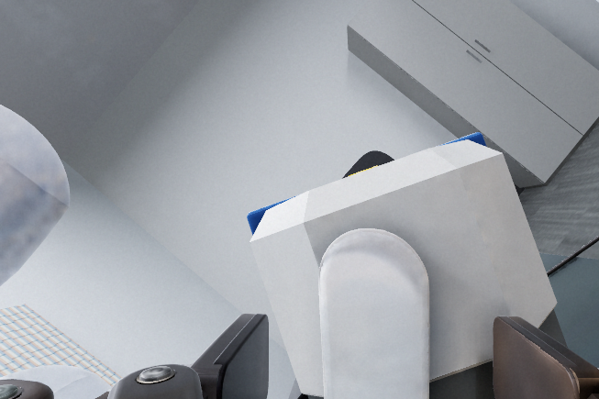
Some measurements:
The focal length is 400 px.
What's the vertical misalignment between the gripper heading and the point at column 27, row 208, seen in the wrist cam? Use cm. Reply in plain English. In the wrist camera image, the vertical offset of the point at column 27, row 208 from the gripper's pointing line is 3.3 cm up.
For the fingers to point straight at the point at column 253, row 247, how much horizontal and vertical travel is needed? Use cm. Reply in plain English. The end effector points straight at the point at column 253, row 247 after shifting 4.2 cm to the left and 2.2 cm up.
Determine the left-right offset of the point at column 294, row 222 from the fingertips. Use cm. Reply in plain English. The off-center distance of the point at column 294, row 222 from the gripper centerline is 2.5 cm to the left.
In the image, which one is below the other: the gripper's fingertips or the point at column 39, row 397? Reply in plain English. The point at column 39, row 397 appears below the gripper's fingertips in the image.
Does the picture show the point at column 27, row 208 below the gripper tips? No.
